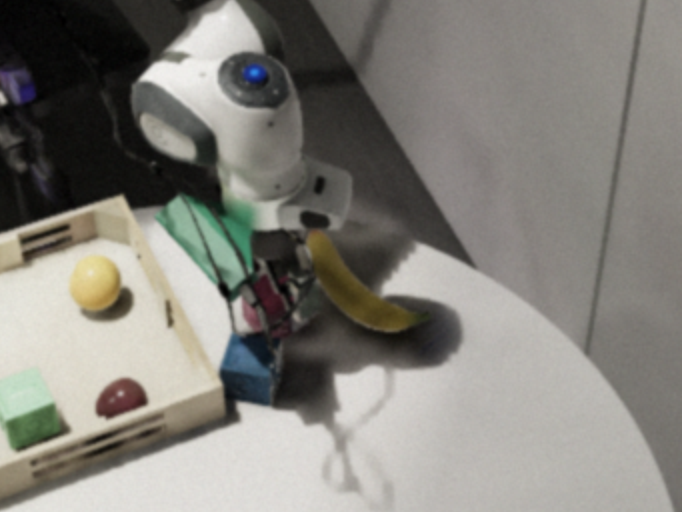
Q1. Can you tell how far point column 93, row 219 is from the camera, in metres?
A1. 2.25

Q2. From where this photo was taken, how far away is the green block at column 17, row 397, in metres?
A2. 2.06

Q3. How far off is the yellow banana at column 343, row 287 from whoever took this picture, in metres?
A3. 2.18

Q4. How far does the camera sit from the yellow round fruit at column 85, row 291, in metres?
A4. 2.16

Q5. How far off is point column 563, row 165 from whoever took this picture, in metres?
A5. 2.74

